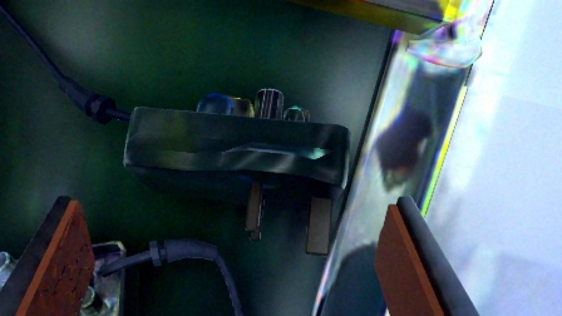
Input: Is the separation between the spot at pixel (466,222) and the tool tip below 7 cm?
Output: No.
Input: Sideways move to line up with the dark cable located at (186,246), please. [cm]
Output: Left: 2 cm.
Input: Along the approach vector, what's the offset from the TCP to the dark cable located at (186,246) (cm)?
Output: Roughly 3 cm.
